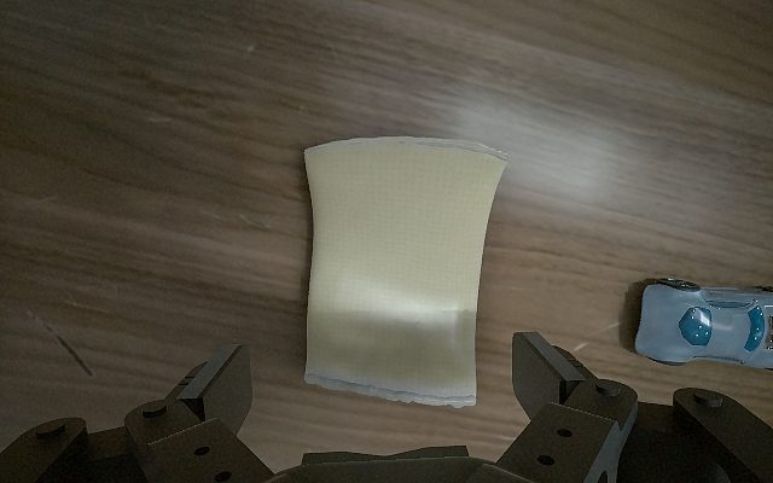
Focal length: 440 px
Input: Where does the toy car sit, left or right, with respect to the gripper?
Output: With respect to the fingers, the toy car is located on the right.
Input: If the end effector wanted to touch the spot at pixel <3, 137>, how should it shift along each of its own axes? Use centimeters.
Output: In gripper coordinates, the offset from the fingertips to the spot at pixel <3, 137> is 15.2 cm left, 7.7 cm up and 4.4 cm forward.
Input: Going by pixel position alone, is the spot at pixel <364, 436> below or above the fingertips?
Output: The spot at pixel <364, 436> appears below the fingertips in the frame.
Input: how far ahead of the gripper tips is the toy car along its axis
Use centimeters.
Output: Along where the gripper points, the separation between its tips and the toy car is 2.1 cm.
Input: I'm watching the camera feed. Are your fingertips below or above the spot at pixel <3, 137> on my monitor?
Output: In the image, the fingertips are below the spot at pixel <3, 137>.
